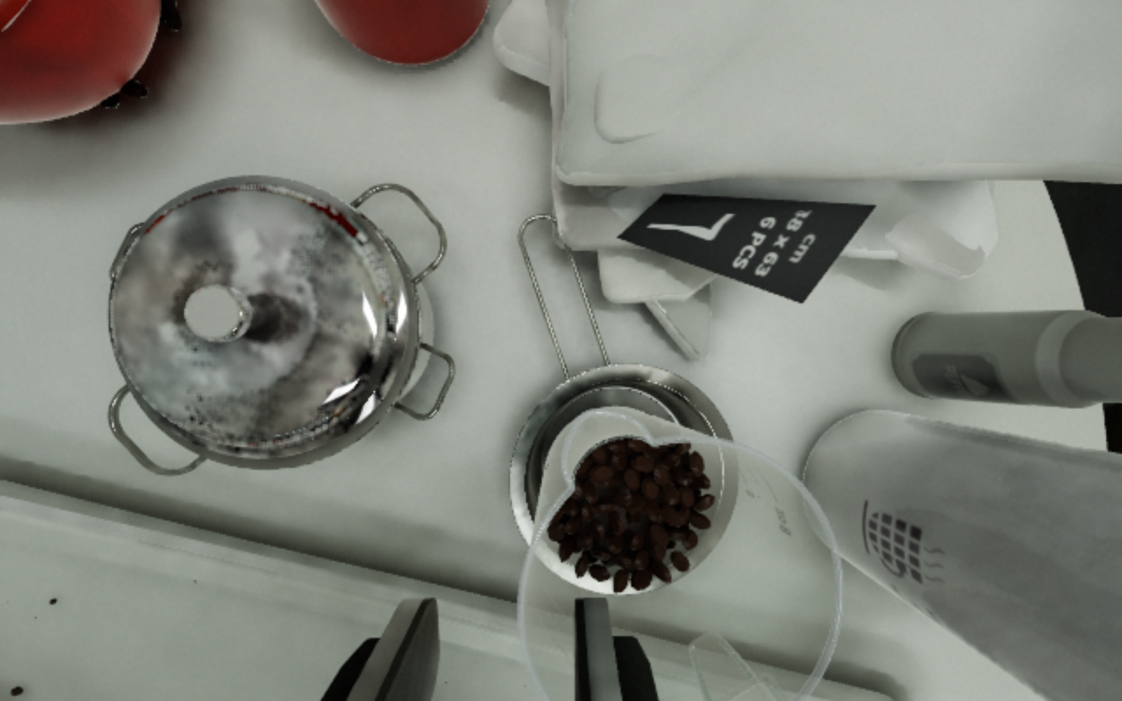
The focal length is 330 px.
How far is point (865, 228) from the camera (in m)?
0.140
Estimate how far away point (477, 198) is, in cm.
16.0
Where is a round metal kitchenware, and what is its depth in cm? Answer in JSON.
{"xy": [300, 325], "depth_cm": 10.5}
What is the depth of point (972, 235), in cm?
14.2
